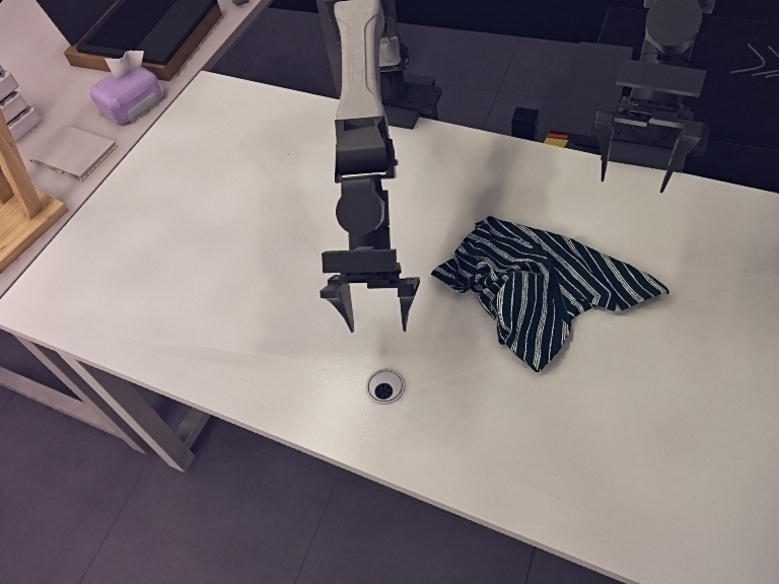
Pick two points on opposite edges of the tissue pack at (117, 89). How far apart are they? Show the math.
Real size ≈ 13.8 cm
Opposite edges: (93, 102), (152, 73)
Size in the image = √((152 − 93)² + (102 − 73)²) = 66 px
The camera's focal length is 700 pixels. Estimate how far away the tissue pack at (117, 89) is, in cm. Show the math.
Distance = focal length × real size ÷ size in the image = 700 × 13.8 ÷ 66 = 146.4 cm
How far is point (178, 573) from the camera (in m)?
1.68
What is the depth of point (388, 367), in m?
1.08
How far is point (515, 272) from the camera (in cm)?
110.1
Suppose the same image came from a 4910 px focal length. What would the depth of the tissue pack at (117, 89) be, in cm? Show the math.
Distance = focal length × real size ÷ size in the image = 4910 × 13.8 ÷ 66 = 1026.6 cm
